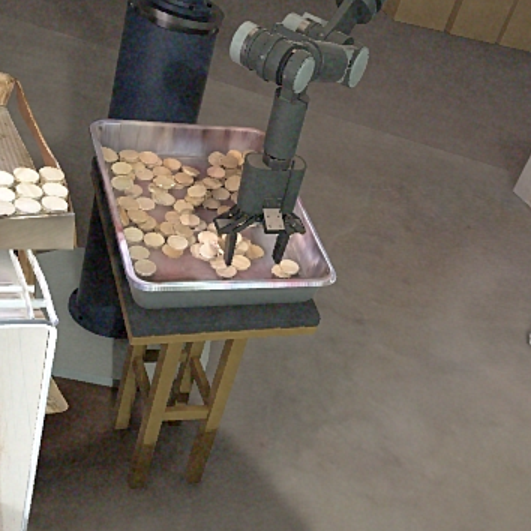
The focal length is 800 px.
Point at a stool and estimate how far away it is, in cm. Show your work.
Position in the image: (228, 318)
Endpoints: (124, 321), (314, 305)
Size in pixels = sqrt((314 - 124)^2 + (321 - 305)^2) = 191 px
Physical size ≈ 31.5 cm
Depth = focal length * physical size / size in pixels = 800 * 31.5 / 191 = 131.9 cm
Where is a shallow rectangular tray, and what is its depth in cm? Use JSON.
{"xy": [197, 288], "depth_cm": 123.0}
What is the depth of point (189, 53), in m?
1.557
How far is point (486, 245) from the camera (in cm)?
314.3
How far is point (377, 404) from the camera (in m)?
2.136
